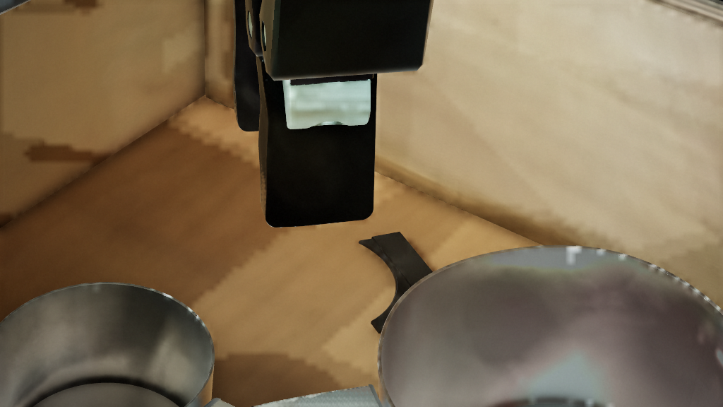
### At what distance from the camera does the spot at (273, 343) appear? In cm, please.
Approximately 49.0 cm.

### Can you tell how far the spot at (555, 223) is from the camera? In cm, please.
52.3 cm, roughly.

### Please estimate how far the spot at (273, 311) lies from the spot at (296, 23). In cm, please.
The distance is about 20.8 cm.

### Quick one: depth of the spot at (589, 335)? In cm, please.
46.2 cm.

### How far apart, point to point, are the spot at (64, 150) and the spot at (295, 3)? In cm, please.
The distance is about 25.2 cm.

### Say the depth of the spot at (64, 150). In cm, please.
It's roughly 53.8 cm from the lens.

